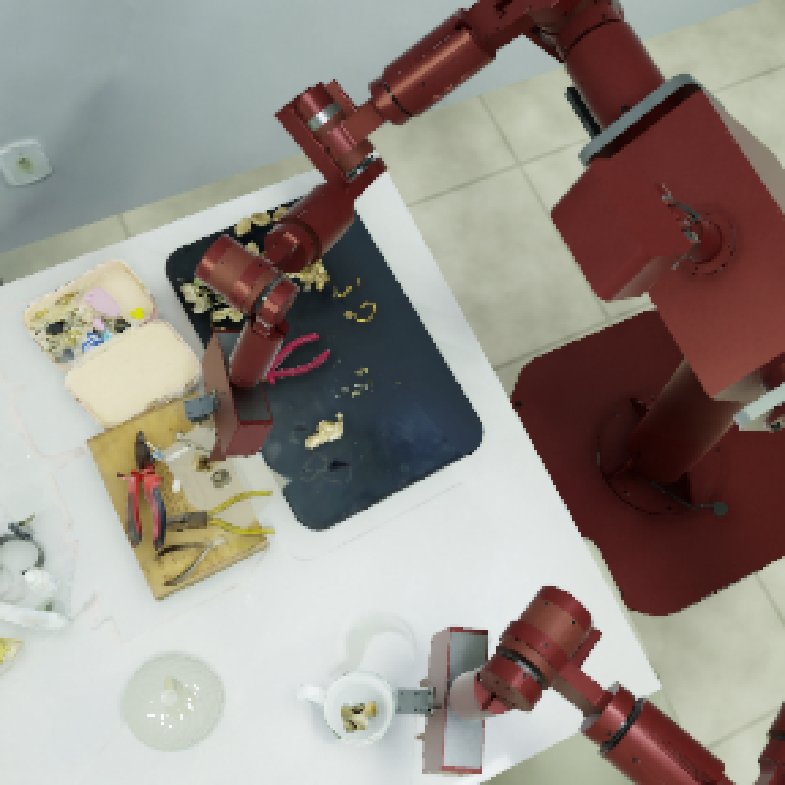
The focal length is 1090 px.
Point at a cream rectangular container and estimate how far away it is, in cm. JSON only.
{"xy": [113, 380], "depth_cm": 150.1}
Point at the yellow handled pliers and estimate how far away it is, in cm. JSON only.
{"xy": [178, 524], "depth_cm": 141.3}
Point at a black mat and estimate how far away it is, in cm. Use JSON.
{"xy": [412, 418], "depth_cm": 152.0}
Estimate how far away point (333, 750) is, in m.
1.378
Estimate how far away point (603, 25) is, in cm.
125.9
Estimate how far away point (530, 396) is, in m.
2.132
